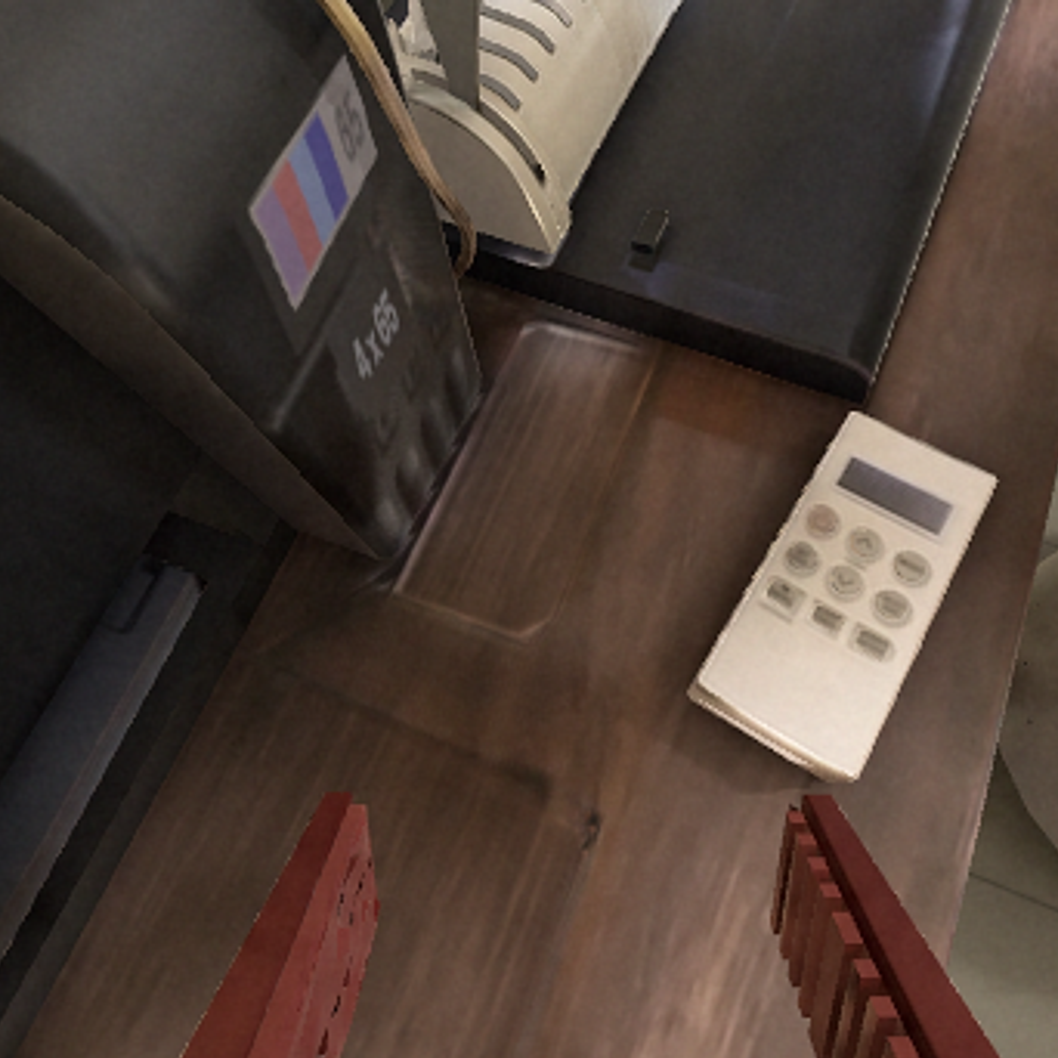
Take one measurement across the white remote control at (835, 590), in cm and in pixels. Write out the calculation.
Actual size: about 5.1 cm
Edge pixels: (767, 557), (924, 635)
Apparent size = sqrt((924 - 767)^2 + (635 - 557)^2) = 175 px
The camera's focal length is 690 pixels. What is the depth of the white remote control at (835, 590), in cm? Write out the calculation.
Distance = focal length * actual size / apparent size = 690 * 5.1 / 175 = 20.1 cm
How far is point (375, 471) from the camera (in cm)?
20.5
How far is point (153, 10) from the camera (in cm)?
10.4
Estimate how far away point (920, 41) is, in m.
0.285
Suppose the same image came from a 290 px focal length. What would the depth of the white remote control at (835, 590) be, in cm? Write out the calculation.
Distance = focal length * actual size / apparent size = 290 * 5.1 / 175 = 8.5 cm
